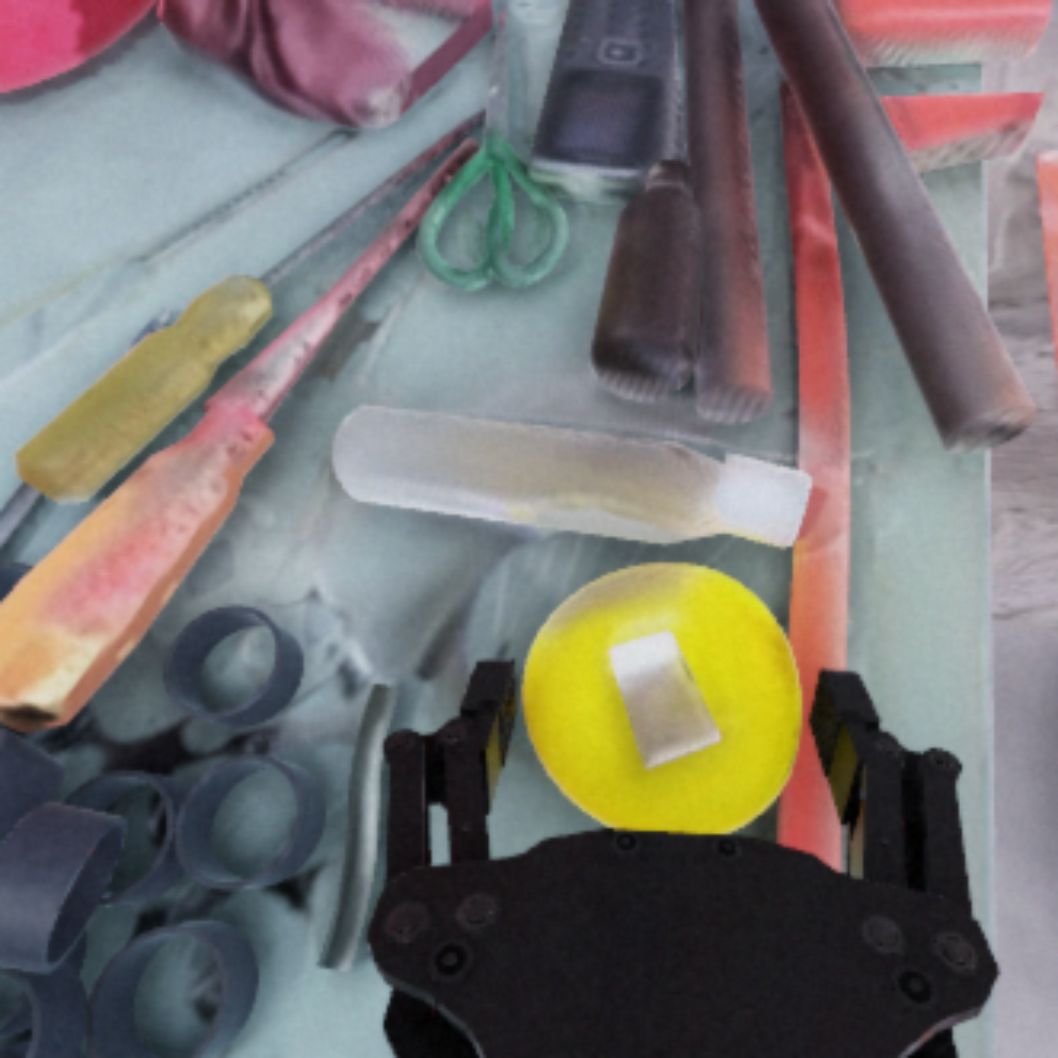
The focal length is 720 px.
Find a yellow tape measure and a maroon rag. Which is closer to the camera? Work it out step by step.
Yellow tape measure: pixel (615, 730), depth ≈ 16.2 cm
Maroon rag: pixel (279, 14), depth ≈ 27.2 cm
Comparison: 16.2 < 27.2
Closer: yellow tape measure
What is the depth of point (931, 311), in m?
0.199
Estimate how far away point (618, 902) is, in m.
0.108
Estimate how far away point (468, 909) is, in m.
0.105
